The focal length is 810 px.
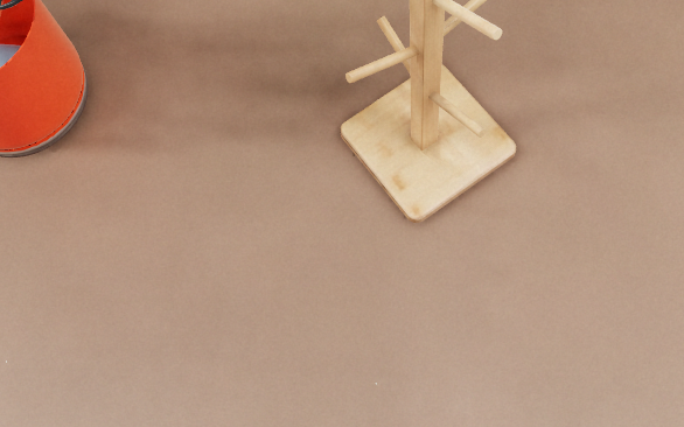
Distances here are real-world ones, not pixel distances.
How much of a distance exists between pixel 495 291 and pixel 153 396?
16.10 inches

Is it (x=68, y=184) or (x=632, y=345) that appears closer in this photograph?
(x=632, y=345)

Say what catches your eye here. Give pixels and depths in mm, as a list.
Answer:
- wooden mug tree (446, 125): 1007 mm

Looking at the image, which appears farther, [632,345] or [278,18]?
[278,18]

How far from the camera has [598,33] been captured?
1.054 m

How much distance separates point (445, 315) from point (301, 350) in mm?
169

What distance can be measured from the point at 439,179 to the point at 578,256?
18.5 centimetres

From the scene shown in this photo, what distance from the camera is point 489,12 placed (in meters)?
1.078

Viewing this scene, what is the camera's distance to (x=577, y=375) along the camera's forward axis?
896 millimetres

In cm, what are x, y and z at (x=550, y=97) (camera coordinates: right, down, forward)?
(26.2, -14.6, 102.5)

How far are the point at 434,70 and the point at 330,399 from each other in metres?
0.377

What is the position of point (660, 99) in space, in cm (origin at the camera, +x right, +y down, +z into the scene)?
(39.5, -14.1, 101.2)

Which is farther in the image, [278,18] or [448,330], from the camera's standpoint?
[278,18]

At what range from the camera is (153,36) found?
1.105 meters

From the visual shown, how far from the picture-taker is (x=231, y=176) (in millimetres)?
1017

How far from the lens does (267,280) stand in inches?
37.92

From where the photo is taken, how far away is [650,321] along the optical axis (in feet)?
2.990

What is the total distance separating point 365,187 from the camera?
998mm
